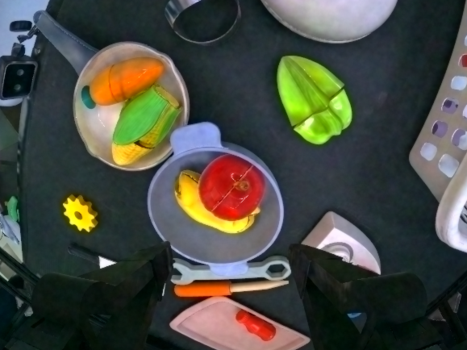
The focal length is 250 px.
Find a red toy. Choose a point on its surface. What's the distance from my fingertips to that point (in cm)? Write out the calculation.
Where the fingertips would meet: pixel (230, 253), depth ≈ 13.1 cm
Red toy: pixel (230, 168), depth ≈ 18.7 cm
Forward = object depth - fingertip depth = 18.7 - 13.1 = 5.6 cm
Right of the fingertips ≈ 0.0 cm
Down from the fingertips ≈ -4.7 cm
Distance = √(forward² + right² + down²) = √(5.6² + 0.0² + (-4.7)²) = 7.3 cm
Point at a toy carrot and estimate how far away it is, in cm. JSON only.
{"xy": [102, 85], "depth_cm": 18.4}
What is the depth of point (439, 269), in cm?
29.1
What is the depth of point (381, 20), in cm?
13.6
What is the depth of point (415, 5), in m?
0.15
